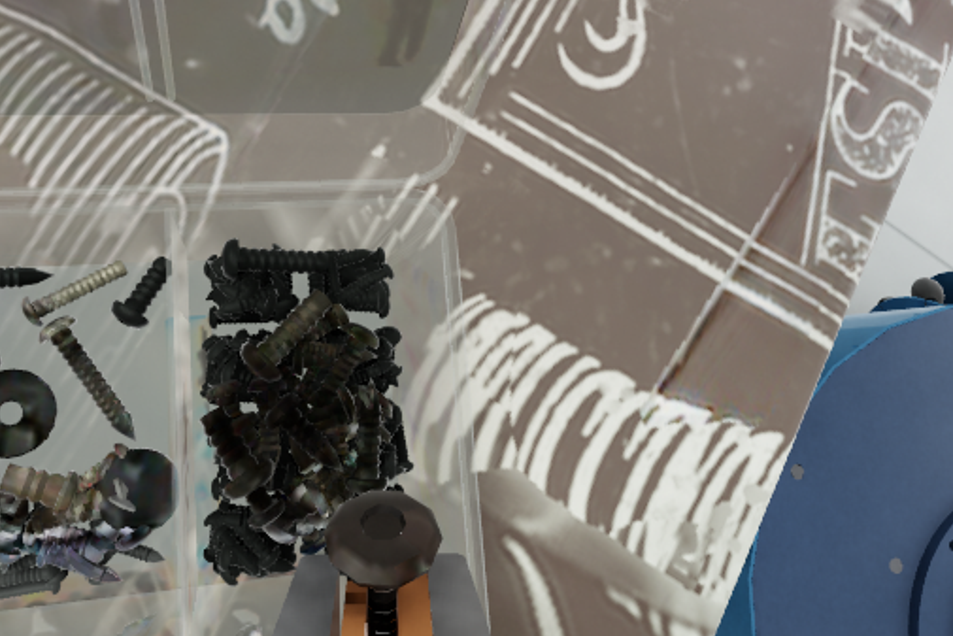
1. How do I get my jaws over to the dark screw at x=304, y=435? Need all three directions. A rough figure will do.
left 0.01 meters, up 0.00 meters and forward 0.05 meters
